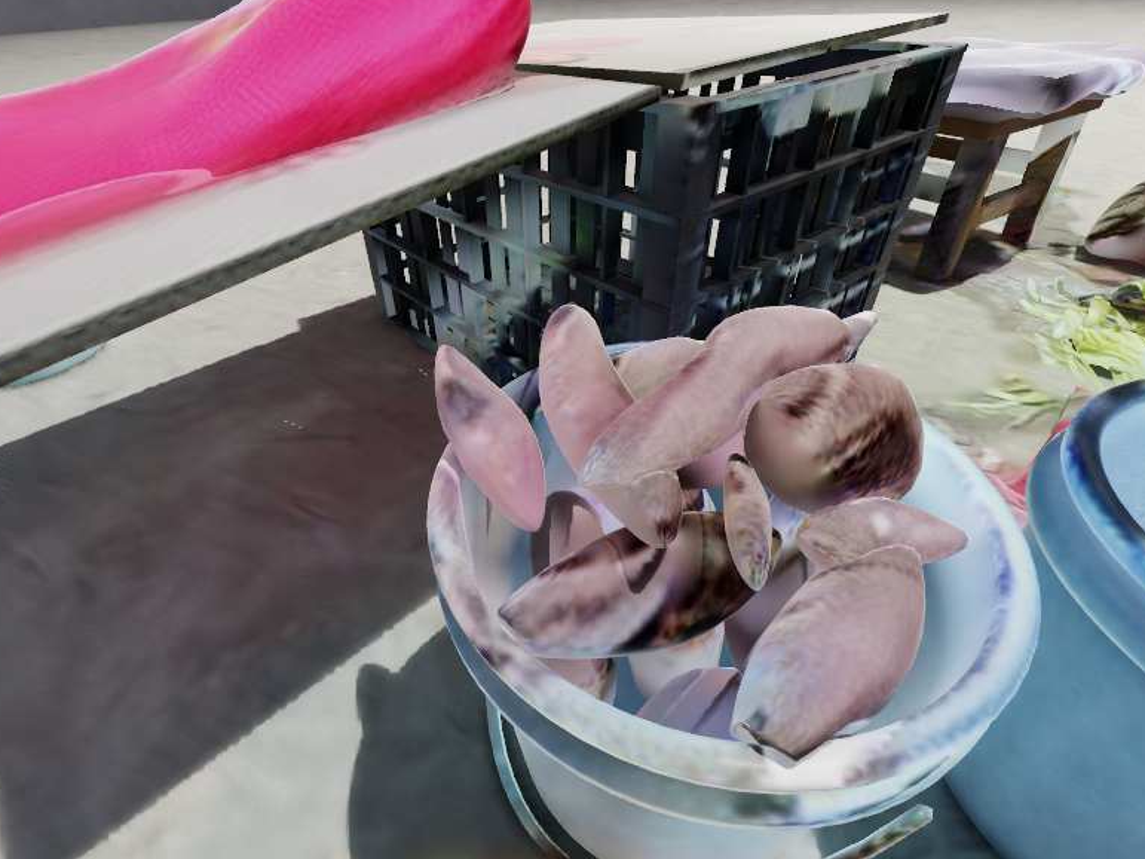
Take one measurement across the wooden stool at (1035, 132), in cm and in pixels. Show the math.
Actual span ≈ 26.7 cm
Edge pixels: (1032, 240), (1039, 43)
Span in the image = √((1039 - 1032)² + (240 - 43)²) = 197 px
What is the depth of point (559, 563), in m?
0.187
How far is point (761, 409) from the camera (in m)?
0.176
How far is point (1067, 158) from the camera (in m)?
0.817
